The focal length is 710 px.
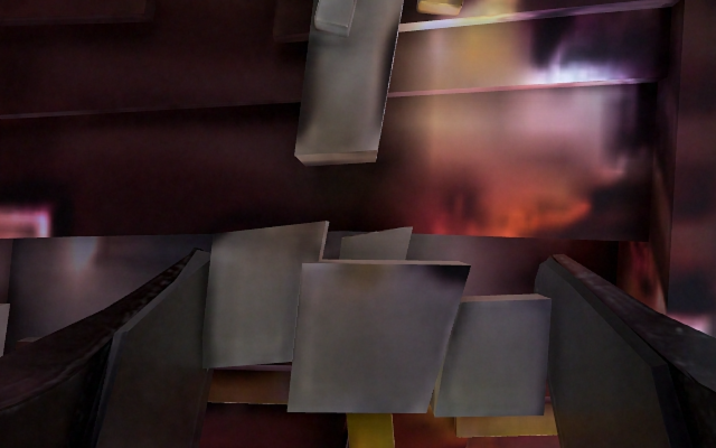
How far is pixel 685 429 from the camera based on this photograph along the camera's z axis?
0.277ft

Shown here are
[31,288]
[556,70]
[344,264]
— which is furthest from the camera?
[31,288]

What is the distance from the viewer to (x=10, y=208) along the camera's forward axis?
17.6 centimetres

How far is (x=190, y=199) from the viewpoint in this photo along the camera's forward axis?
175 mm

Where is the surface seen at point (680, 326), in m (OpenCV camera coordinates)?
(0.046, 0.014, 0.100)

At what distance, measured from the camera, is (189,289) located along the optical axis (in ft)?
0.406

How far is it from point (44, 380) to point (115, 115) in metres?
0.107

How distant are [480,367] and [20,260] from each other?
0.134 m

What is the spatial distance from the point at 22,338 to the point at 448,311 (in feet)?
0.430

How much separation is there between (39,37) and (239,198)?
6.1 cm

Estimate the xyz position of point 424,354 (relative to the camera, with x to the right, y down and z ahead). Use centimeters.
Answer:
(1.2, 2.4, 12.8)

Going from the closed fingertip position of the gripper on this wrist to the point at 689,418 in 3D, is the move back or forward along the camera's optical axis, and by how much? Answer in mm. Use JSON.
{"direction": "back", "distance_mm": 60}

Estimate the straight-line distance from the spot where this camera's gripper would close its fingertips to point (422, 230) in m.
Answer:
0.033

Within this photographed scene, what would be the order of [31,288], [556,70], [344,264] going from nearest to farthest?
[344,264] → [556,70] → [31,288]

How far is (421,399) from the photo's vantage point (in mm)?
128

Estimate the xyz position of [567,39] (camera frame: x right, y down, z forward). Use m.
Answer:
(0.050, -0.044, 0.168)

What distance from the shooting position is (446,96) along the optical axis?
0.571 ft

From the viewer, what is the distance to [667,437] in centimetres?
8.4

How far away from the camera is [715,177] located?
0.525 feet

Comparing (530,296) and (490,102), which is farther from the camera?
(490,102)

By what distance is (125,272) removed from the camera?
19.7 cm

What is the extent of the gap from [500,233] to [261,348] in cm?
7.0

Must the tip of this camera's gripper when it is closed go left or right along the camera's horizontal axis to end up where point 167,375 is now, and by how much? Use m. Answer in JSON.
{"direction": "left", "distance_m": 0.034}

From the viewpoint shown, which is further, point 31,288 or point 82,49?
point 31,288

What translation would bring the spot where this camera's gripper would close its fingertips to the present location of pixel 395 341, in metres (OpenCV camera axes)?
(0.003, 0.016, -0.015)

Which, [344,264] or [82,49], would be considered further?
[82,49]
